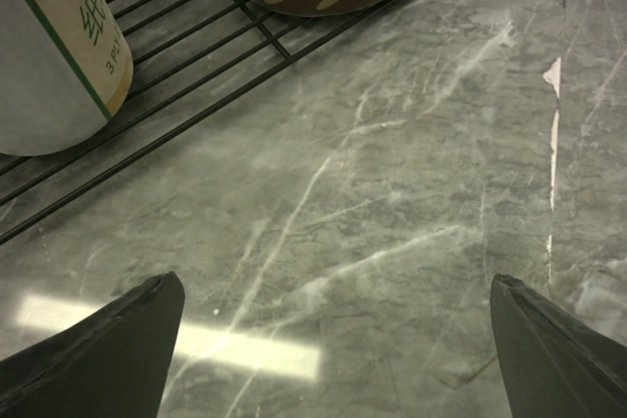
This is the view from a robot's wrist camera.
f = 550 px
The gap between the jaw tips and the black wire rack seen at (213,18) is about 227 millimeters.
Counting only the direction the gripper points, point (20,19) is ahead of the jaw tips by 112 millimeters.
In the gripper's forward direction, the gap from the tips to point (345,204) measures 107 millimeters.
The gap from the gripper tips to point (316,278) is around 135 millimeters.
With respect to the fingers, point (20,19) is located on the left.
